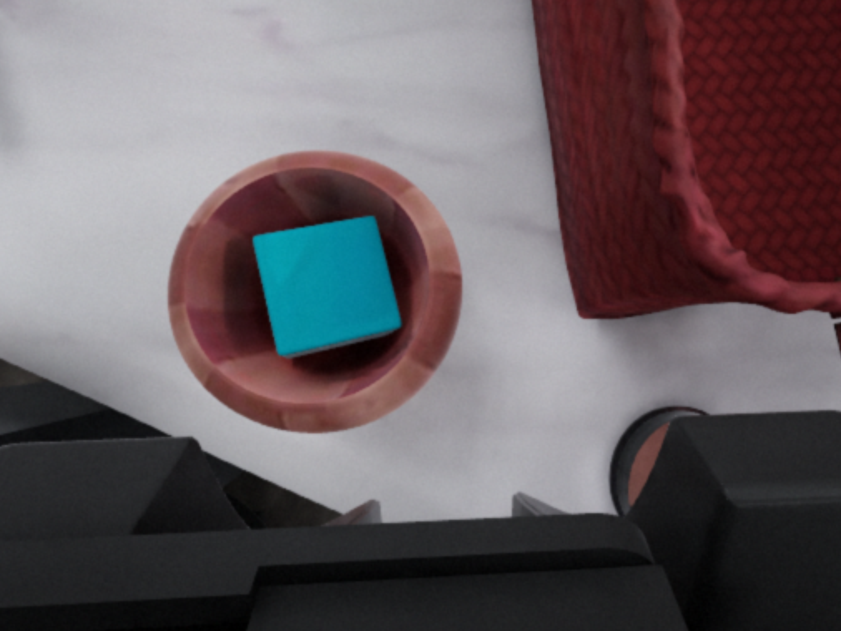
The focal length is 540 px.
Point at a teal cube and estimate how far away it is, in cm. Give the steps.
Location: (309, 276)
Edges: (266, 298), (388, 271)
Span in pixels = √((388 − 266)² + (298 − 271)²) = 125 px
Physical span ≈ 3.8 cm
Depth = focal length × physical span / span in pixels = 540 × 3.8 / 125 = 16.4 cm
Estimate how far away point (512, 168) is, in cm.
33.9
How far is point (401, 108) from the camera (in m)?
0.337
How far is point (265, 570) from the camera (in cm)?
3.8
